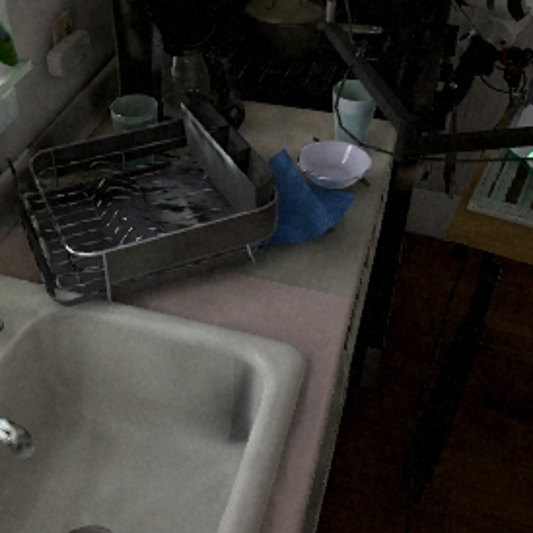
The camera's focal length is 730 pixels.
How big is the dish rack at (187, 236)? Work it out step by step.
True span ≈ 43.8 cm
Opposite edges: (29, 242), (269, 167)
Apparent span = sqrt((269 - 29)^2 + (242 - 167)^2) = 251 px
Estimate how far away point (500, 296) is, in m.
2.43
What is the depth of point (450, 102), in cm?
177.2
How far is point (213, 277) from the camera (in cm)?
119.8
